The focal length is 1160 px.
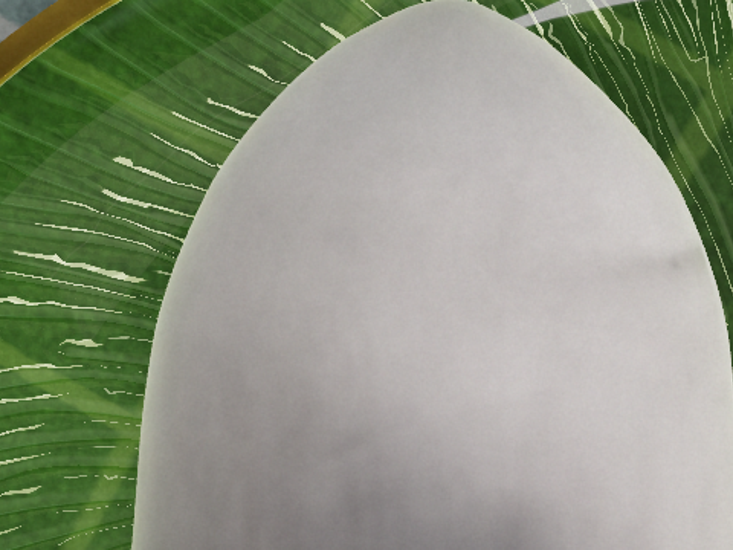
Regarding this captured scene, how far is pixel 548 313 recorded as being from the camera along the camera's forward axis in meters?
0.084

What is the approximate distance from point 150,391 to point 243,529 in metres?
0.018

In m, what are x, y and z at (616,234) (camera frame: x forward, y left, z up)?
(0.088, -0.019, 0.003)

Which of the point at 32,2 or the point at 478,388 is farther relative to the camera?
the point at 32,2

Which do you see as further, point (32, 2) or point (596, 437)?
point (32, 2)

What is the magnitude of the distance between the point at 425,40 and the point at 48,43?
46 millimetres

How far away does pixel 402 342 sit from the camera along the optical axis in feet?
0.274

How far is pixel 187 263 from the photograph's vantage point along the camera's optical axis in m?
0.097

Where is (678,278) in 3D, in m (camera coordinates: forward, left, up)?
(0.090, -0.024, 0.000)

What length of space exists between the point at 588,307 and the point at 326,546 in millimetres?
26

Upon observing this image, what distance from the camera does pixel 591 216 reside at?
87 millimetres

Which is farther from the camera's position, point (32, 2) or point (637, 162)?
point (32, 2)

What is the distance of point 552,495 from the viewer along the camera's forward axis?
0.084m

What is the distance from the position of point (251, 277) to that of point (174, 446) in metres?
0.016

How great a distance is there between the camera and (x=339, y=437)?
84mm

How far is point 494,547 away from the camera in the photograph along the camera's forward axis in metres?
0.083

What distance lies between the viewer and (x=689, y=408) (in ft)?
0.294

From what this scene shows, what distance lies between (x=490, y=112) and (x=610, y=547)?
0.034 metres

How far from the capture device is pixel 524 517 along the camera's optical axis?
0.083 metres

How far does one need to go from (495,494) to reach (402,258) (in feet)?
0.060

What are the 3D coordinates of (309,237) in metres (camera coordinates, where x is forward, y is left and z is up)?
(0.087, 0.004, 0.003)
